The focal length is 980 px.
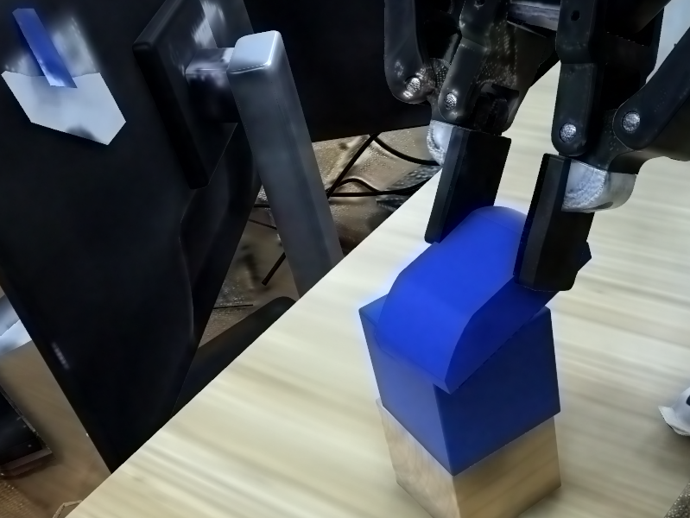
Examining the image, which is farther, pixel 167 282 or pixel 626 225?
pixel 167 282

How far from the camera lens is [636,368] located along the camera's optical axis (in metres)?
0.454

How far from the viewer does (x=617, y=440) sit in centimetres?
42.0

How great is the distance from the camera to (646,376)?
1.469 feet

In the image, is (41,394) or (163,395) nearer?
(163,395)

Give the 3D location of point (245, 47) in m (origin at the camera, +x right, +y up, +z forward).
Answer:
(-0.074, 0.158, 0.747)

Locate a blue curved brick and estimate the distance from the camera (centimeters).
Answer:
[445,346], 27.8 centimeters

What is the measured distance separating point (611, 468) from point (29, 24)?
41.8 cm

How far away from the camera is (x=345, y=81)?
1.078 meters

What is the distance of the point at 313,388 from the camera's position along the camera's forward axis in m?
0.490

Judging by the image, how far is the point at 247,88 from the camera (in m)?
0.721

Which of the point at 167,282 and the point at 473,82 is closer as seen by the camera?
the point at 473,82

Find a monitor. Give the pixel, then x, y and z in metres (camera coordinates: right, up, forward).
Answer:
(120, 48), at (-0.153, 0.143, 0.681)

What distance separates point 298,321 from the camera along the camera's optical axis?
1.765 feet

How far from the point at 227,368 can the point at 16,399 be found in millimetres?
605

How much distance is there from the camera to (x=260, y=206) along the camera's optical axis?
1.201 m

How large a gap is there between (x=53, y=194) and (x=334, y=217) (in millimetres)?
582

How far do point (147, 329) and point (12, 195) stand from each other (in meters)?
0.154

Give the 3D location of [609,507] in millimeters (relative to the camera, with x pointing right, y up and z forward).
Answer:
(108, -101, 392)
